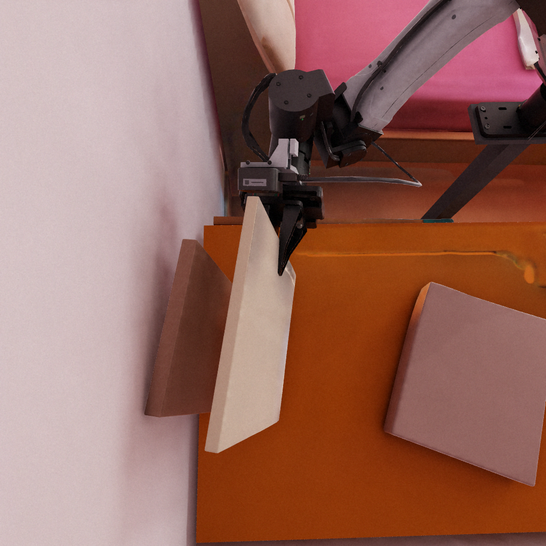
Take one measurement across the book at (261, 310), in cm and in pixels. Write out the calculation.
Actual span ≈ 21.7 cm
Endpoints: (240, 442), (275, 232)
Span in the image = √((275 − 240)² + (442 − 232)²) = 213 px
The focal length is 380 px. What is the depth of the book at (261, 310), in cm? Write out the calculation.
Depth = focal length × actual span ÷ span in the image = 380 × 21.7 ÷ 213 = 38.7 cm
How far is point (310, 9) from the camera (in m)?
1.015
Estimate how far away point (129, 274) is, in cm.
33.4
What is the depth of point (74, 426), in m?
0.232
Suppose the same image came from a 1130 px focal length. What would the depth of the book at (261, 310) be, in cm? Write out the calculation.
Depth = focal length × actual span ÷ span in the image = 1130 × 21.7 ÷ 213 = 115.1 cm
